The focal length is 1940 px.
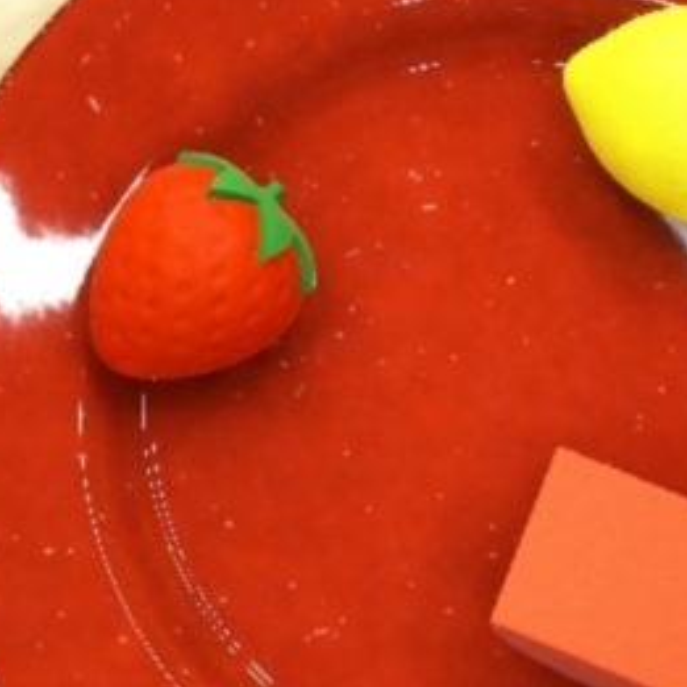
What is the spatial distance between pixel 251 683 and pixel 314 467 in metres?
0.05

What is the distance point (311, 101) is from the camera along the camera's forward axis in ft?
1.42

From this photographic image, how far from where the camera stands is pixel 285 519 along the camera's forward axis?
409 millimetres

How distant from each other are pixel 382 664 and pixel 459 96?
0.417 ft

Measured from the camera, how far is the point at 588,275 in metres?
0.42

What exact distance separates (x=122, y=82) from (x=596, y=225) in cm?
10.8

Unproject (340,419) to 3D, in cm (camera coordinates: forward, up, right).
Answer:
(41.4, -1.6, -0.1)

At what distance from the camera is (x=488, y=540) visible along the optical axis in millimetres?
408

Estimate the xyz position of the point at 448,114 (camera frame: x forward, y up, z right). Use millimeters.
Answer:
(433, 51, 24)

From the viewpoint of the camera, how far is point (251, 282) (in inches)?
15.10

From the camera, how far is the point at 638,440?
413 mm

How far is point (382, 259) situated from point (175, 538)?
75 mm

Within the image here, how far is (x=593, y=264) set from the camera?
0.42m

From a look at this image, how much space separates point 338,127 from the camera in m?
0.43
